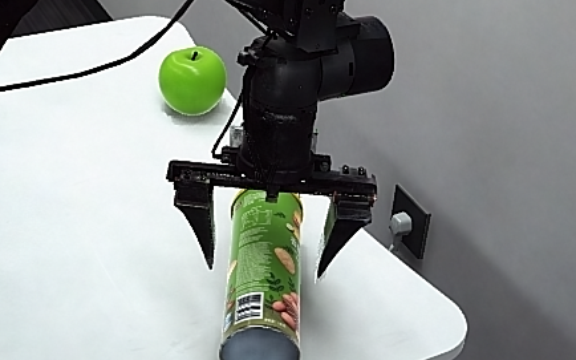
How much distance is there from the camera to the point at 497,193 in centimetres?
147.0

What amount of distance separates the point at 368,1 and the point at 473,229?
1.266 feet

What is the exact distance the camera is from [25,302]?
1.011 metres

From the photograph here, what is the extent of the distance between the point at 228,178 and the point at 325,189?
8.0 centimetres

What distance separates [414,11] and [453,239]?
33.2cm

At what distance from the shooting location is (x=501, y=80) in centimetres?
141.1

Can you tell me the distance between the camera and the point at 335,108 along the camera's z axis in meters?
1.830

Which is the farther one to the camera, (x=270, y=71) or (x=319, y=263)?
(x=319, y=263)

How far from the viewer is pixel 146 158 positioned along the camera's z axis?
48.00 inches

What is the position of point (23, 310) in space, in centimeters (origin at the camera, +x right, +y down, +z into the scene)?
(-24.1, 11.8, 100.2)

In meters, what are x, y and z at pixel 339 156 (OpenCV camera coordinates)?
(0.086, -0.040, 1.852)

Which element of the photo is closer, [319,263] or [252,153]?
[252,153]

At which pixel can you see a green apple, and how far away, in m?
(187, 83), 1.255 m

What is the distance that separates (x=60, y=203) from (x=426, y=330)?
1.311 ft

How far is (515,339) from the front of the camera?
4.926 ft

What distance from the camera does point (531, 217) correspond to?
4.637 ft

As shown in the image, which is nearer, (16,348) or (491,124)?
(16,348)

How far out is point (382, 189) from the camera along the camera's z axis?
174.3 cm
